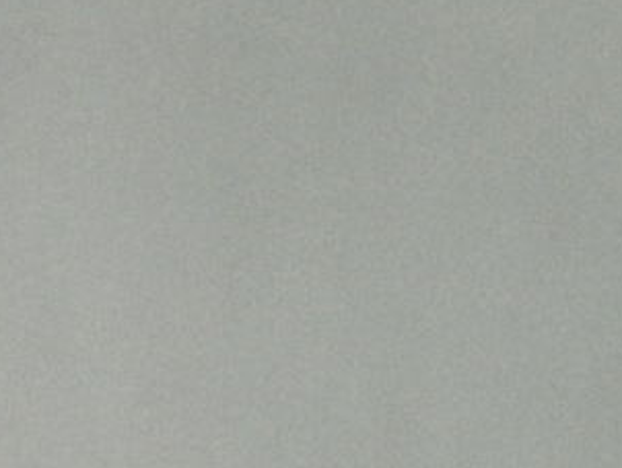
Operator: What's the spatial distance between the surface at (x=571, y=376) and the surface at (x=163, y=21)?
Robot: 11.2 centimetres
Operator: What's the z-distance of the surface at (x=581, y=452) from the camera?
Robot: 31.8 centimetres
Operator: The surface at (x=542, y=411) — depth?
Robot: 31.8 centimetres
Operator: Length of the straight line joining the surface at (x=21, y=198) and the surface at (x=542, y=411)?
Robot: 11.8 centimetres
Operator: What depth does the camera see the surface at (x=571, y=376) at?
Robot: 31.8 centimetres
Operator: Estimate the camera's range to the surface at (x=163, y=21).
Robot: 32.1 centimetres
